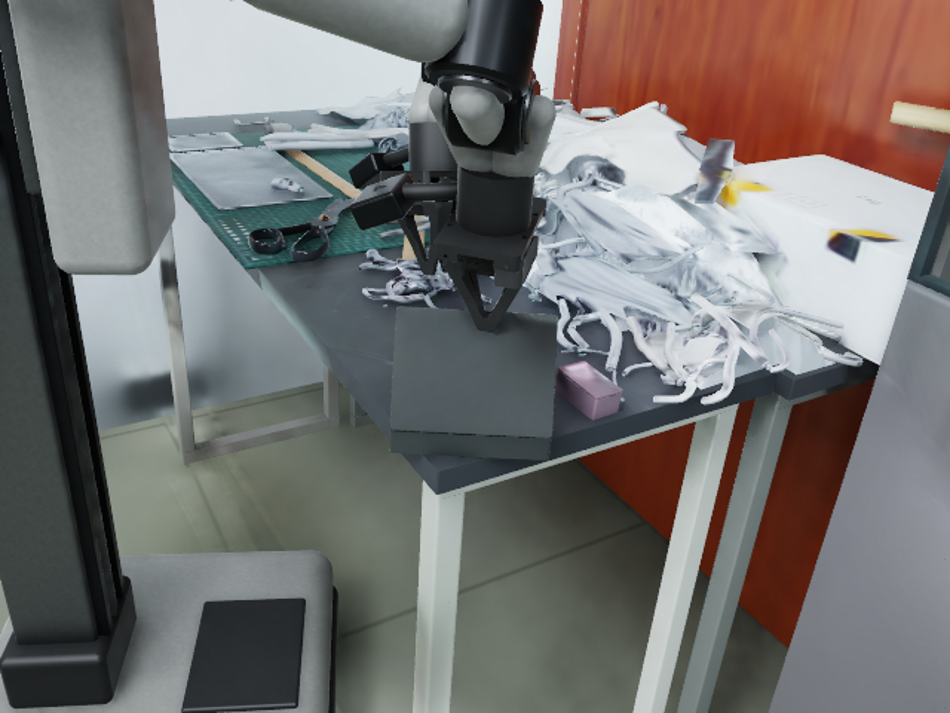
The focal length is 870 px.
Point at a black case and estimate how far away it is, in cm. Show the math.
Pixel: (475, 388)
Endpoints: (392, 379), (555, 388)
Apparent size = sqrt((555 - 392)**2 + (388 - 379)**2) = 163 px
True size ~ 13.5 cm
Depth = focal length * true size / apparent size = 870 * 13.5 / 163 = 72.1 cm
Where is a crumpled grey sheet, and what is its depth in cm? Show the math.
Pixel: (601, 294)
Endpoints: (550, 274), (683, 306)
Apparent size = sqrt((683 - 550)**2 + (306 - 274)**2) = 137 px
True size ~ 15.4 cm
Depth = focal length * true size / apparent size = 870 * 15.4 / 137 = 97.8 cm
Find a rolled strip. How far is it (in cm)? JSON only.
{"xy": [637, 333], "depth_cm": 94.6}
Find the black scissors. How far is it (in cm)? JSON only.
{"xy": [313, 232], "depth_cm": 113.1}
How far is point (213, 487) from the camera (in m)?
1.866
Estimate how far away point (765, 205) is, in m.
1.024
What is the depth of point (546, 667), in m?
1.493
